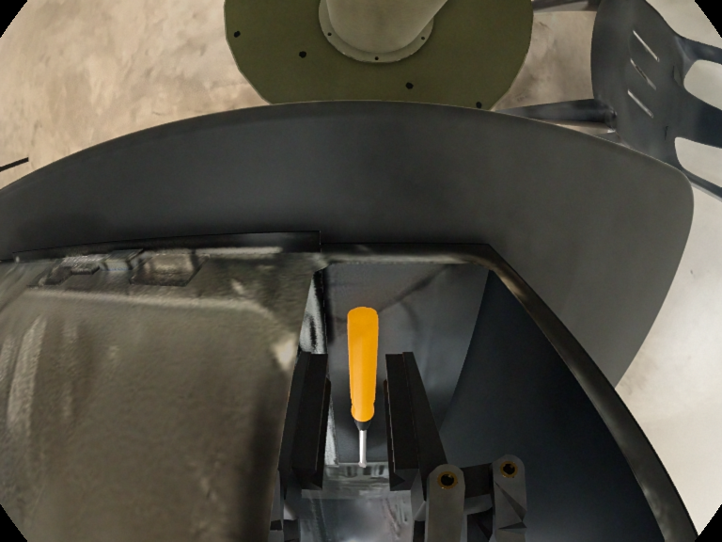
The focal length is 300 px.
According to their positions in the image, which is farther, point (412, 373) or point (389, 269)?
point (389, 269)

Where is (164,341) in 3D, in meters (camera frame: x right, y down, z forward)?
(-0.060, 0.021, 0.075)

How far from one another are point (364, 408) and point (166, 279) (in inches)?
5.20

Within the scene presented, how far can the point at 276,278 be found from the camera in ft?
0.359

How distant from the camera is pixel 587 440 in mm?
61

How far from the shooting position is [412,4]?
19.8 centimetres

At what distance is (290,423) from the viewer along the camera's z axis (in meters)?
0.090

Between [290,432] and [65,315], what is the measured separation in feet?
0.348

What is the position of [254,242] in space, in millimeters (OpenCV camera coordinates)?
(-48, -13, 127)

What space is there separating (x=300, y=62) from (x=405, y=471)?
535 mm

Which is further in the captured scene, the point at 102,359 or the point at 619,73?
the point at 619,73

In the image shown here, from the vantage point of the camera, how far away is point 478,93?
43.1 cm

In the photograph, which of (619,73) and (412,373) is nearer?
(412,373)

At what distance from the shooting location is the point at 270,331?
0.270 ft

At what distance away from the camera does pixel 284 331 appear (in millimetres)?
82

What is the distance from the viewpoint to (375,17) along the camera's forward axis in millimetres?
239

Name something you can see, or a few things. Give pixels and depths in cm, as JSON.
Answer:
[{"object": "yellow screwdriver", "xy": [360, 373], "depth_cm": 15.2}]

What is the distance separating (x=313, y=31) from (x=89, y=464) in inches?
21.91
